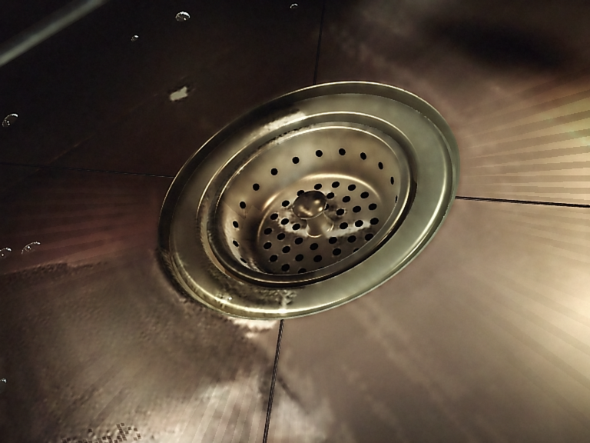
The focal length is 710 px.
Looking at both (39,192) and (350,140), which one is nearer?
(350,140)

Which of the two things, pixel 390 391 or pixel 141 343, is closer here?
pixel 390 391

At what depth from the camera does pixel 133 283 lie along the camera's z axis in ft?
0.838

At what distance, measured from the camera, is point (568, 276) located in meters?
0.200

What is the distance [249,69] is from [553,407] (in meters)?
0.203

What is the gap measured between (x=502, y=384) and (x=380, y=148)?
114mm

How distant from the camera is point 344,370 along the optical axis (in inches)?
8.02

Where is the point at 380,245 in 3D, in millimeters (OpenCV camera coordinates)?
(29, 8, 238)

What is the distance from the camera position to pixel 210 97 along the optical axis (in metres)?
0.317

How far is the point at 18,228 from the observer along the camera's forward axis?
298 millimetres

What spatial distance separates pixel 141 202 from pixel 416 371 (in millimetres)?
139

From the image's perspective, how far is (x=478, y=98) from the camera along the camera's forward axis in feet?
0.852

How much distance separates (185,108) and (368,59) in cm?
8.4

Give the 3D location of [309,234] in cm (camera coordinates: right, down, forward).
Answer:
(0.6, 0.5, 27.5)

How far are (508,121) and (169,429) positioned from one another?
152 millimetres

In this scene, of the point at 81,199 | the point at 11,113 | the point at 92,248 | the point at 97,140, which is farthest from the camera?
the point at 11,113

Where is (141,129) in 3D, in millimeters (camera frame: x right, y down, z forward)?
(-69, -41, 317)

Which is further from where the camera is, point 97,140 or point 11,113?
point 11,113

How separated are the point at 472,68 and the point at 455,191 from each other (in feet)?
0.205

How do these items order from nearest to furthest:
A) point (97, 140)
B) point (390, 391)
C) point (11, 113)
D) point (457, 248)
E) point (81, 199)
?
1. point (390, 391)
2. point (457, 248)
3. point (81, 199)
4. point (97, 140)
5. point (11, 113)

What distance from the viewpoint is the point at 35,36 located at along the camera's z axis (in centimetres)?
40.5

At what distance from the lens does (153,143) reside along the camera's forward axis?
0.308m

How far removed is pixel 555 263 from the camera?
0.204 metres
